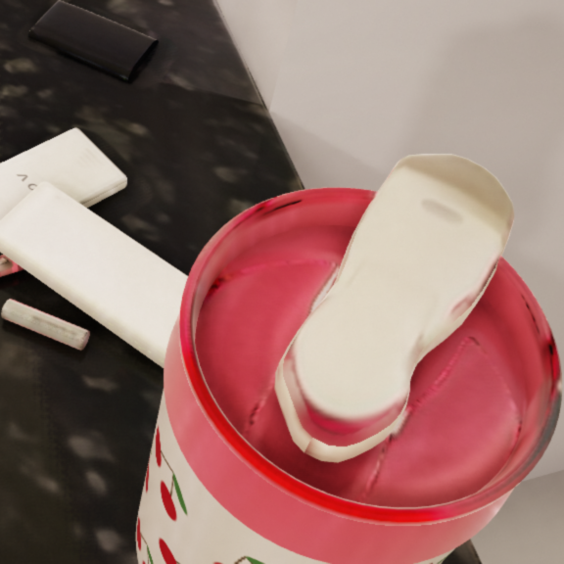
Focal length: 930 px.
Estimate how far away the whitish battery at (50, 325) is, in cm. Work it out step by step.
Real size ≈ 4.5 cm
Opposite edges: (3, 306), (87, 341)
Size in pixels = √((87 - 3)² + (341 - 306)²) = 91 px
Depth = focal length × real size / size in pixels = 930 × 4.5 / 91 = 46.0 cm
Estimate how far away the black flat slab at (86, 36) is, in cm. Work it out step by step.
Real size ≈ 7.1 cm
Opposite edges: (42, 17), (142, 60)
Size in pixels = √((142 - 42)² + (60 - 17)²) = 109 px
Depth = focal length × real size / size in pixels = 930 × 7.1 / 109 = 60.6 cm
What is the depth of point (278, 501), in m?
0.192
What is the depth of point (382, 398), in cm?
19.9
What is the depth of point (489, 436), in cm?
21.1
